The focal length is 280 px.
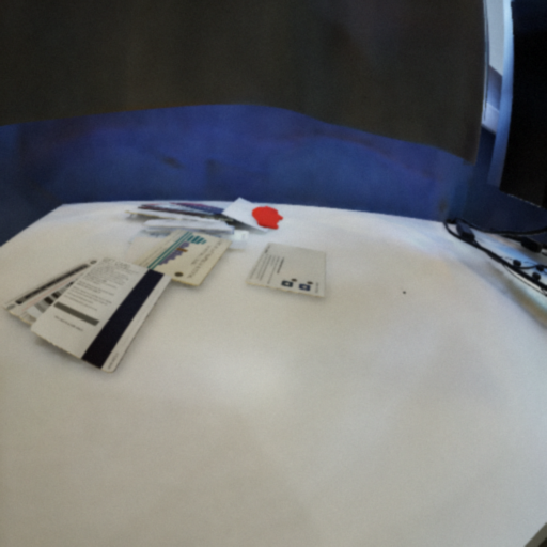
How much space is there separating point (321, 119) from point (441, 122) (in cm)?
18.2

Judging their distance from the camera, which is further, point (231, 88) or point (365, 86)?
point (365, 86)

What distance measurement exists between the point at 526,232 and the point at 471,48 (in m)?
0.291

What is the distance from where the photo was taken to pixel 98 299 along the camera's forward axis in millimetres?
134

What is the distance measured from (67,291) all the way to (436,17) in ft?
1.792

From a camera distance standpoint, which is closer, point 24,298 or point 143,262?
point 24,298

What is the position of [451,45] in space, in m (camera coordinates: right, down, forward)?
(0.261, -0.334, 0.251)

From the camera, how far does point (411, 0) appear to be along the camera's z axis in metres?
0.245

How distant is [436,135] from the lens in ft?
1.064

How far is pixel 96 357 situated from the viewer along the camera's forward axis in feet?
0.341

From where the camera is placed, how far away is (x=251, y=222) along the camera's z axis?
295 millimetres

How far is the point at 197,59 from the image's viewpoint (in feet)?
0.788

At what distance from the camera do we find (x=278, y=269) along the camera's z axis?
21.1 cm

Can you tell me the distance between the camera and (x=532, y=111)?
201 millimetres

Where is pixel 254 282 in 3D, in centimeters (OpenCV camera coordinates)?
(-1.3, 0.6, 18.8)

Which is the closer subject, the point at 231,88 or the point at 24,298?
the point at 24,298

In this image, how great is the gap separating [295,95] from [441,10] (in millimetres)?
304
